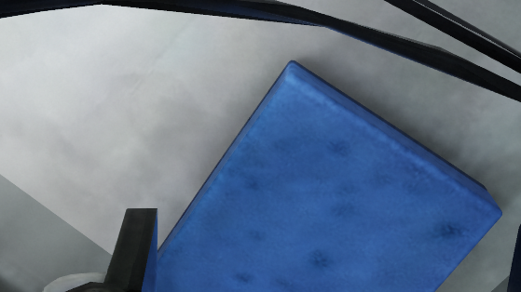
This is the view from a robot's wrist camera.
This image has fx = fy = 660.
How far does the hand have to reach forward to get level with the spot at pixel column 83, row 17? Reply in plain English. 44 millimetres from the fingertips.
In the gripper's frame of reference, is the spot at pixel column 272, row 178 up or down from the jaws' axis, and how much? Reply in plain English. 7 millimetres up relative to the gripper axis.
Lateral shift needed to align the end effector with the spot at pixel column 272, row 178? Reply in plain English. It comes to 13 millimetres to the left.
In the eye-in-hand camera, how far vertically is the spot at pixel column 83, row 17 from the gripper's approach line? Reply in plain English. It's 49 millimetres up.
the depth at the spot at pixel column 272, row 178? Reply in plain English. 185 millimetres, roughly.
